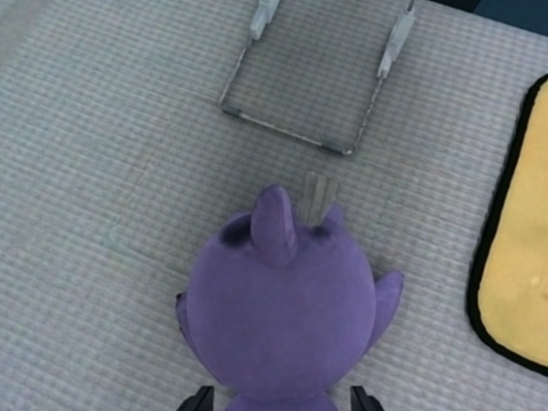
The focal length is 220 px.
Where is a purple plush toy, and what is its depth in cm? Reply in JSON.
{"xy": [309, 292], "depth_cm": 10.8}
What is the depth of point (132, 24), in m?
0.241
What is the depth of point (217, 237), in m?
0.133
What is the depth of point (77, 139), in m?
0.219
